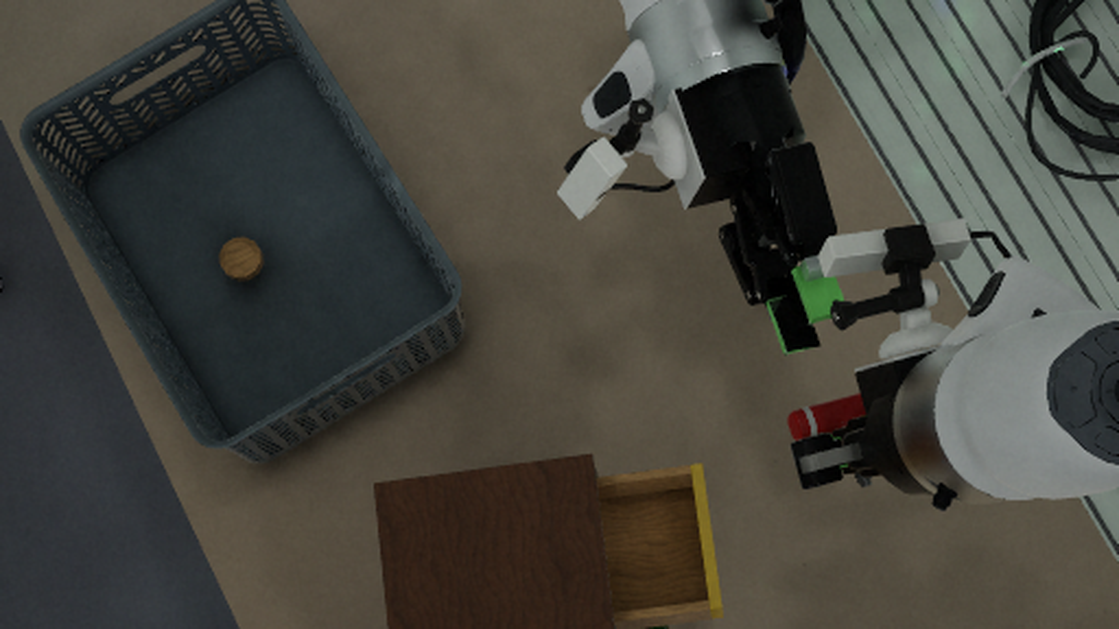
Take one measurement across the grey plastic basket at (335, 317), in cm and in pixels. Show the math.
Physical span ≈ 31.9 cm
Edges: (139, 46), (357, 408)
Span in the image = √((357 − 139)² + (408 − 46)²) = 423 px
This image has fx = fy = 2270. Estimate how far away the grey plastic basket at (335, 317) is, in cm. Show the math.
Distance from the camera = focal length × physical span / span in the image = 2270 × 31.9 / 423 = 171.2 cm
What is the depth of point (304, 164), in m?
1.807
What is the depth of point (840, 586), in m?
1.693
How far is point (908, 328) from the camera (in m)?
1.242
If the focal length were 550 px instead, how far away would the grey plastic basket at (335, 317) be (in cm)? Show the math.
Distance from the camera = focal length × physical span / span in the image = 550 × 31.9 / 423 = 41.5 cm
